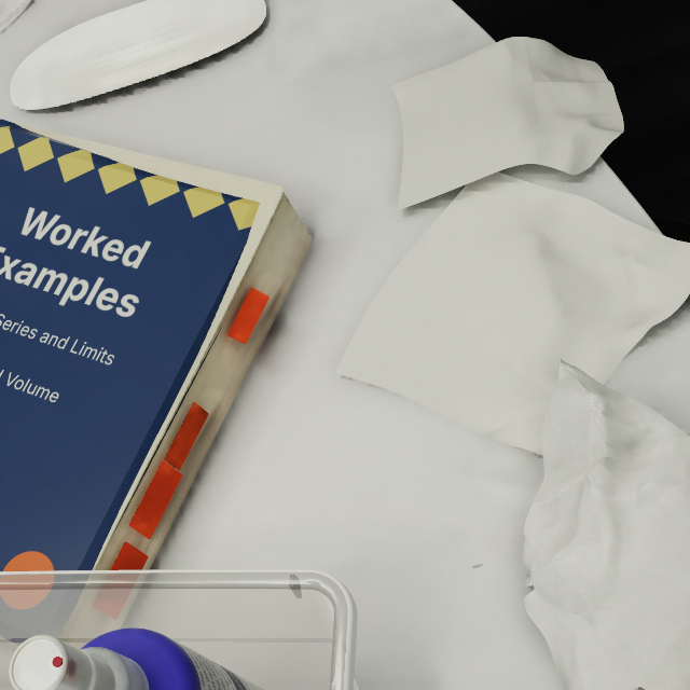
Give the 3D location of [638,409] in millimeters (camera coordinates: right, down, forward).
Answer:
(117, 25, 515)

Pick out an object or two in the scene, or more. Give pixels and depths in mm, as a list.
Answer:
- tissue (533,283): 604 mm
- white oval slab (120,50): 750 mm
- white sheet (486,126): 647 mm

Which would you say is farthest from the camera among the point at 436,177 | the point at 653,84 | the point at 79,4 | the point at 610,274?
the point at 653,84

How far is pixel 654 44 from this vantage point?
1.541 meters

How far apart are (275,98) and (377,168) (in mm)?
80

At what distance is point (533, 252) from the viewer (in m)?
0.613

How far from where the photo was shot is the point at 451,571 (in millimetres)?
563

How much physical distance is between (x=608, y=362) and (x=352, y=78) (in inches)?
8.75

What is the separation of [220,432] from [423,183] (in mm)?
159

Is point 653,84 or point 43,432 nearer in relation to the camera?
point 43,432

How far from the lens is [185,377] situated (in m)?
0.591

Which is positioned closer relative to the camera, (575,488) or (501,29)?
(575,488)

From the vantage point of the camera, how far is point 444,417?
1.956ft

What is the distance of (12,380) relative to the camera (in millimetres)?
612

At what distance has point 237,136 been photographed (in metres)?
0.702

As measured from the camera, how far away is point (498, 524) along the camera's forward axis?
567 millimetres

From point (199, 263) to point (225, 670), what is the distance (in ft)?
0.703

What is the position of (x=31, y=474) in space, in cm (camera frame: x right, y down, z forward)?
(-14.1, 5.9, 58.6)
